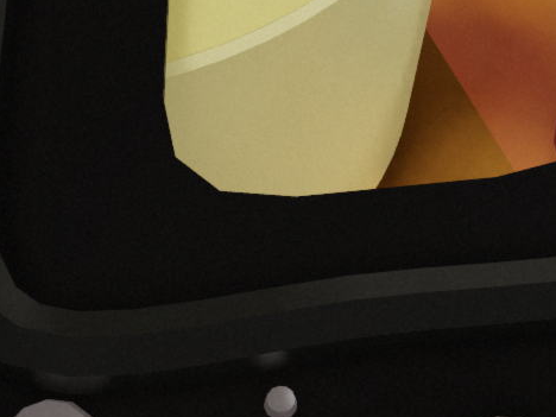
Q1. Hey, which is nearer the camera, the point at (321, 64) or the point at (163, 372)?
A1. point at (163, 372)

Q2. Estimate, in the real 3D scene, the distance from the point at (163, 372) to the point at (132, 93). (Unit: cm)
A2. 2.8

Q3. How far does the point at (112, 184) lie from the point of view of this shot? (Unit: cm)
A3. 9.8

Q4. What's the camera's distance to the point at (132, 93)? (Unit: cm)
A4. 10.4

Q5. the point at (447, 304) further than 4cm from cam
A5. yes

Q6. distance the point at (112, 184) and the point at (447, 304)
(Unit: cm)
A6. 3.1

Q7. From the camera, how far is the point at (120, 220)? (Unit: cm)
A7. 9.7

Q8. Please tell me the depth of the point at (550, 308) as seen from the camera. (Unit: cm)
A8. 9.1

